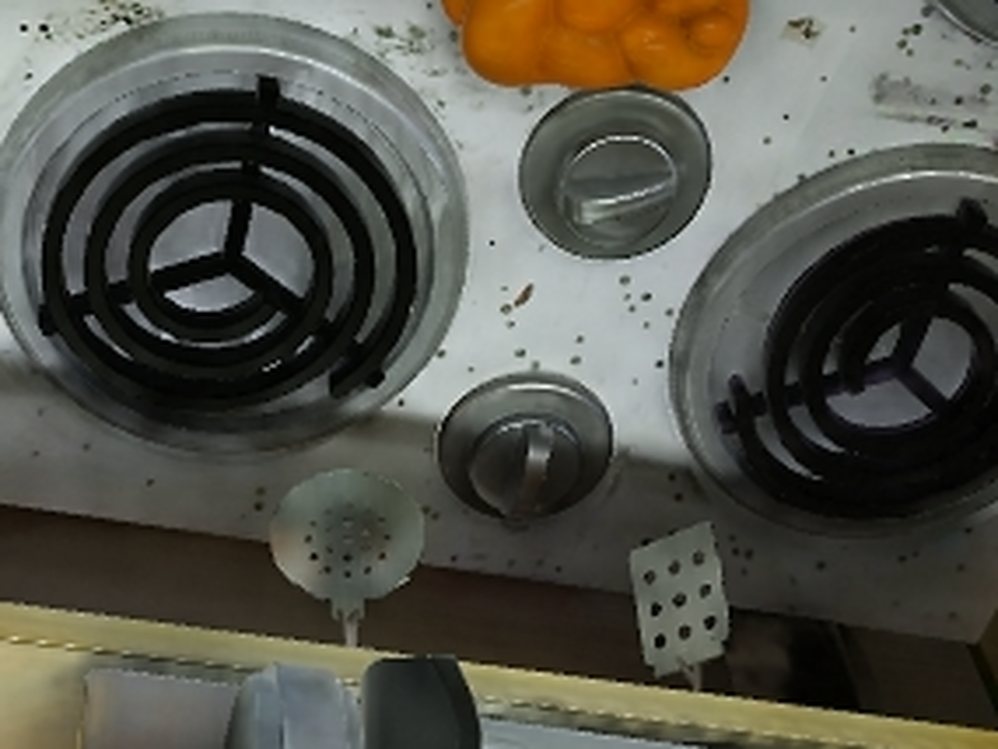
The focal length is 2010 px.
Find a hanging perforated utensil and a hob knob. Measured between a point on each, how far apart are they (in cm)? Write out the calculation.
Hanging perforated utensil: pixel (660, 624), depth ≈ 56.4 cm
Hob knob: pixel (509, 453), depth ≈ 61.0 cm
Gap across the image ≈ 6.6 cm
Depth gap = 61.0 - 56.4 = 4.6 cm
Distance = sqrt(gap across the image^2 + depth gap^2) = sqrt(6.6^2 + 4.6^2) = 8.0 cm
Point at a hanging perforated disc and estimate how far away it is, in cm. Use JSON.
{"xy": [397, 554], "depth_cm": 54.6}
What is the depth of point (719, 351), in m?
0.60
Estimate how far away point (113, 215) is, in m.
0.54
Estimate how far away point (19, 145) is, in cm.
53.4
